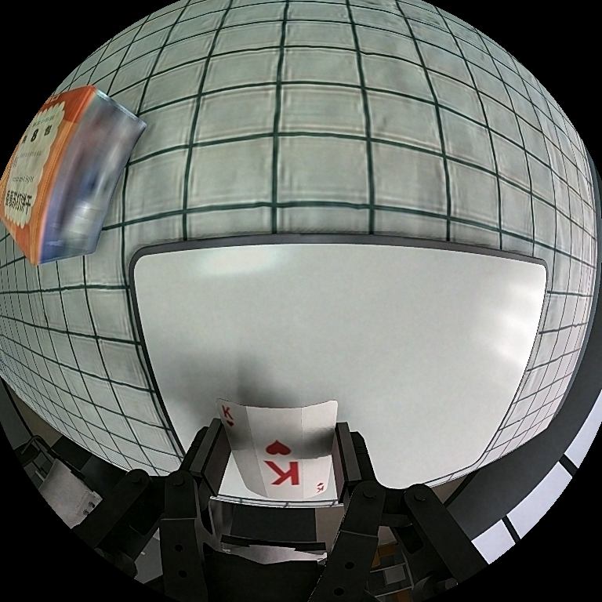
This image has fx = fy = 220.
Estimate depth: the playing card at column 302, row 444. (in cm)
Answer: 8.9 centimeters
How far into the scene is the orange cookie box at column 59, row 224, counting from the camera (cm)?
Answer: 6.3 centimeters
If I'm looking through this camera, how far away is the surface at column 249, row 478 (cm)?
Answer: 10.2 centimeters
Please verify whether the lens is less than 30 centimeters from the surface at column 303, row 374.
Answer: Yes
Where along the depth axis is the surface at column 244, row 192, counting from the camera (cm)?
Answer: 9.8 centimeters
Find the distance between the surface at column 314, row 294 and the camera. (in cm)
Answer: 10.3 centimeters
